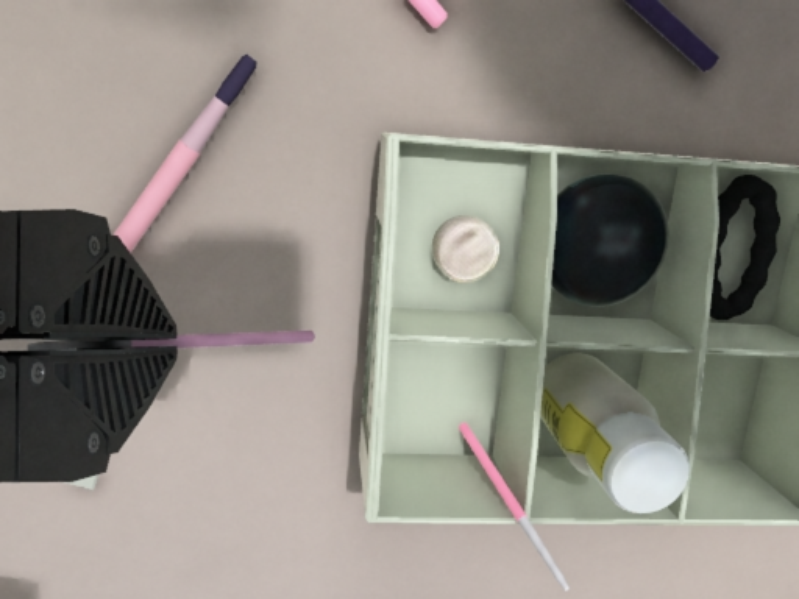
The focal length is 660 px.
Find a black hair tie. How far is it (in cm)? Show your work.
Pixel: (745, 184)
Endpoints: (741, 313), (751, 175)
Apparent size = sqrt((751 - 741)**2 + (313 - 175)**2) = 138 px
Real size ~ 7.0 cm
Depth = focal length * real size / apparent size = 660 * 7.0 / 138 = 33.5 cm
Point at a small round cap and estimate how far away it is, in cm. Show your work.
Pixel: (476, 248)
Endpoints: (465, 215), (465, 282)
Apparent size = 282 - 215 = 67 px
Real size ~ 3.2 cm
Depth = focal length * real size / apparent size = 660 * 3.2 / 67 = 31.5 cm
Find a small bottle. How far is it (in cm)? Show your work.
Pixel: (593, 425)
Endpoints: (575, 467), (645, 397)
Apparent size = sqrt((645 - 575)**2 + (467 - 397)**2) = 99 px
Real size ~ 4.5 cm
Depth = focal length * real size / apparent size = 660 * 4.5 / 99 = 30.0 cm
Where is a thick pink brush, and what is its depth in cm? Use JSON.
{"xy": [163, 181], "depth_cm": 29.7}
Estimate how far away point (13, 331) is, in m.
0.13
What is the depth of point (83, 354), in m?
0.15
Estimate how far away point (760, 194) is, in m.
0.33
